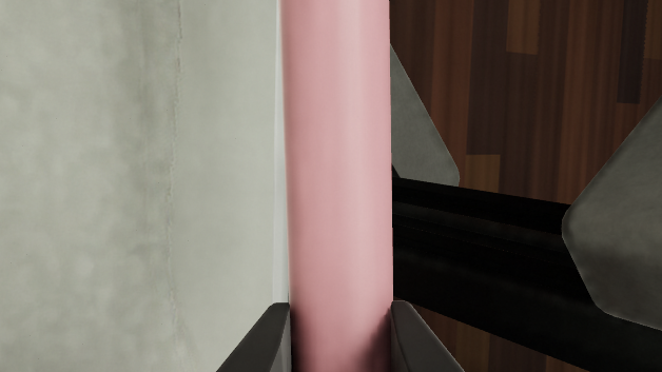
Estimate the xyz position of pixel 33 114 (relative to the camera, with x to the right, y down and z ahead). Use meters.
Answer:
(-0.112, -0.027, 0.264)

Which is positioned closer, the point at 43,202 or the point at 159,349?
the point at 43,202

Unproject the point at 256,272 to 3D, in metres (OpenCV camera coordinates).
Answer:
(-0.035, 0.040, 0.324)

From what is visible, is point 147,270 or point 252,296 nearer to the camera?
point 147,270

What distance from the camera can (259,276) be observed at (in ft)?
1.07

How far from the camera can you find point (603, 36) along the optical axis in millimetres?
1530

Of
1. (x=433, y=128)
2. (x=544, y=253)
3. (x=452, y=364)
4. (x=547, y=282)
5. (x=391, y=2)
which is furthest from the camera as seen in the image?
(x=391, y=2)

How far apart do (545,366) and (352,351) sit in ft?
5.13

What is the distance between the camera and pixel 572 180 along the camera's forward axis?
152.6 cm

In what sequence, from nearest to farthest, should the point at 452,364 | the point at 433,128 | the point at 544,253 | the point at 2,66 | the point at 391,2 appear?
the point at 452,364
the point at 2,66
the point at 544,253
the point at 433,128
the point at 391,2

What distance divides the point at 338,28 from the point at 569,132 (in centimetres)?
150.1

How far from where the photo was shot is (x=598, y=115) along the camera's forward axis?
1551mm

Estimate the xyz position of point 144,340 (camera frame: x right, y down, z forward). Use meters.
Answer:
(-0.079, 0.066, 0.298)

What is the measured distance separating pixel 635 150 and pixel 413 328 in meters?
0.39

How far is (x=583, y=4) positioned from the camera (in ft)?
4.86

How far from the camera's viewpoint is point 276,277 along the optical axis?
1.082 feet

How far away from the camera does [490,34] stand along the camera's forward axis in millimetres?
1336

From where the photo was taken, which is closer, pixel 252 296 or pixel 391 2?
pixel 252 296

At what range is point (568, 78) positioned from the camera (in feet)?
4.86

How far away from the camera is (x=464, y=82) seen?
1.31 meters

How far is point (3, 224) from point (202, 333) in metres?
0.10

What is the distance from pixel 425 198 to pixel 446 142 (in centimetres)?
55.2

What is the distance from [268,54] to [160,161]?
0.07m
